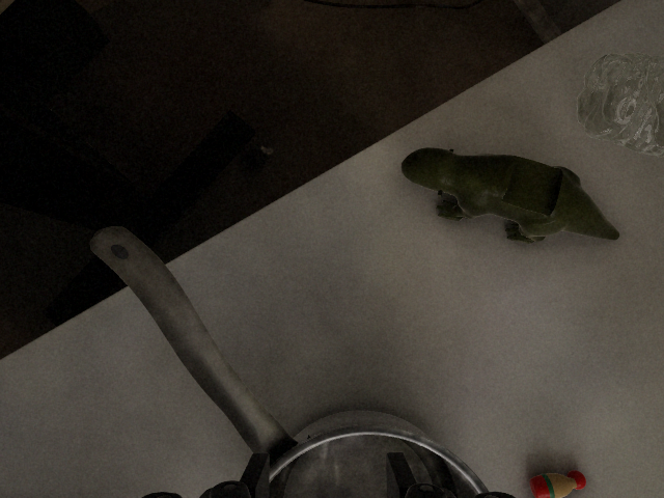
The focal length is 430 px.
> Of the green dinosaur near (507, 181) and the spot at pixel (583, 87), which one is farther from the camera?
spot at pixel (583, 87)
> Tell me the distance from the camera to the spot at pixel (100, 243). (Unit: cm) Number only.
22.6
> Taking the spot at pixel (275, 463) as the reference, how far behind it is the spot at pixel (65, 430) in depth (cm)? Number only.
8.1
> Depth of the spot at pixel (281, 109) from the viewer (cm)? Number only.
112.8
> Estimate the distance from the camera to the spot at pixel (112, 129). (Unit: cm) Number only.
111.8
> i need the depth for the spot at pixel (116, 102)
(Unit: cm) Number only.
112.8
